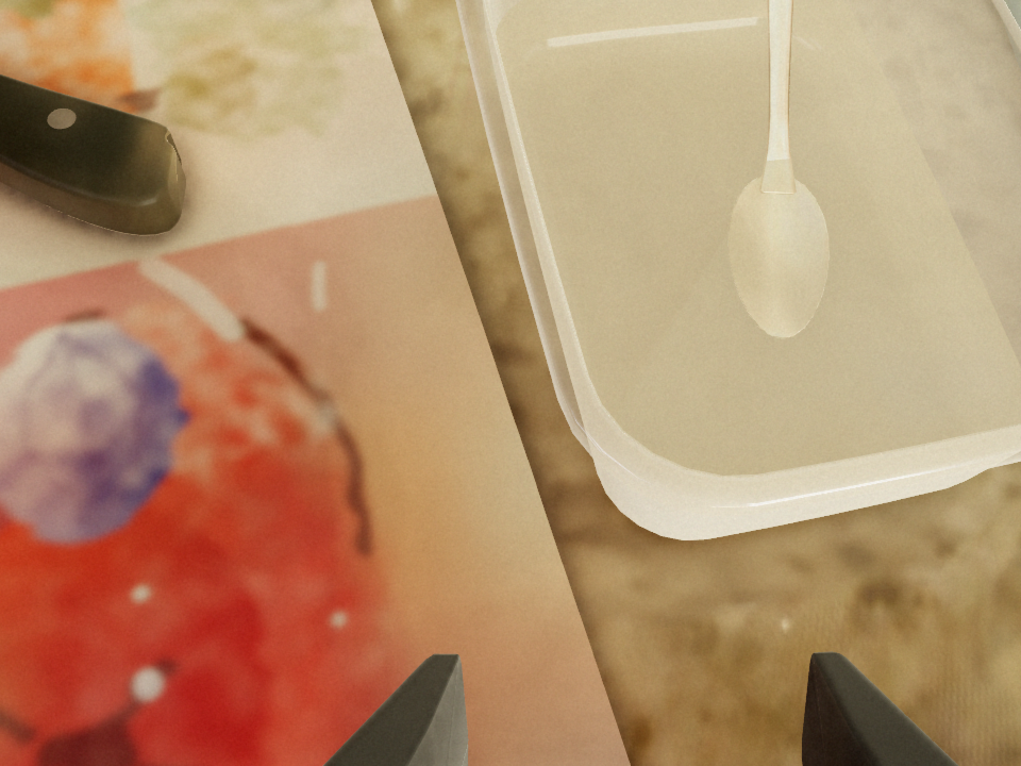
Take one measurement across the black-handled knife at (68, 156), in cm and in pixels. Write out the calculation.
True size ≈ 2.4 cm
Opposite edges: (52, 208), (86, 100)
Size in the image = √((86 − 52)² + (208 − 100)²) = 113 px
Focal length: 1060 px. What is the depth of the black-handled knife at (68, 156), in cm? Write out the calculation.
Distance = focal length × true size ÷ size in the image = 1060 × 2.4 ÷ 113 = 22.5 cm
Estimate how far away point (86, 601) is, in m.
0.186
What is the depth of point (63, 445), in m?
0.199
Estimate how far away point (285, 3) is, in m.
0.257
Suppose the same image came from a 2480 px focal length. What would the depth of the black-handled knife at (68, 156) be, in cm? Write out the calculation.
Distance = focal length × true size ÷ size in the image = 2480 × 2.4 ÷ 113 = 52.7 cm
